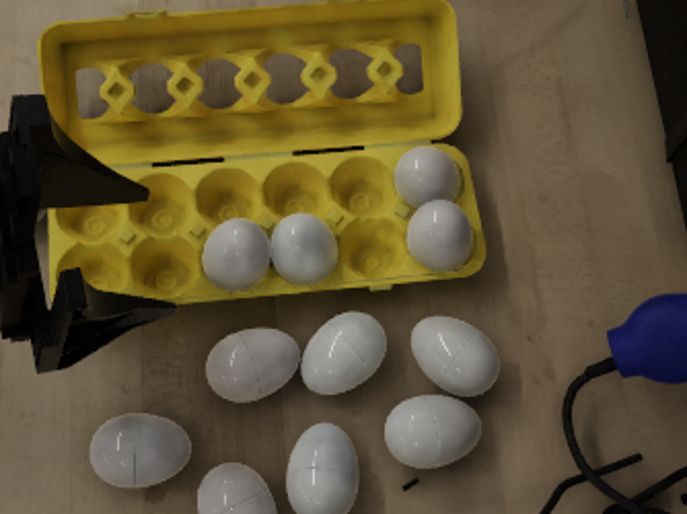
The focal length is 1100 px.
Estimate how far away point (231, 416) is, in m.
0.72
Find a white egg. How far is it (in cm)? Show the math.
Pixel: (245, 251)
Edges: (236, 218), (236, 291)
Apparent size = 291 - 218 = 73 px
Actual size ≈ 5.0 cm
Depth = focal length * actual size / apparent size = 1100 * 5.0 / 73 = 75.3 cm
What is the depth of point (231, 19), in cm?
77.6
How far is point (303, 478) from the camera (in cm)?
66.7
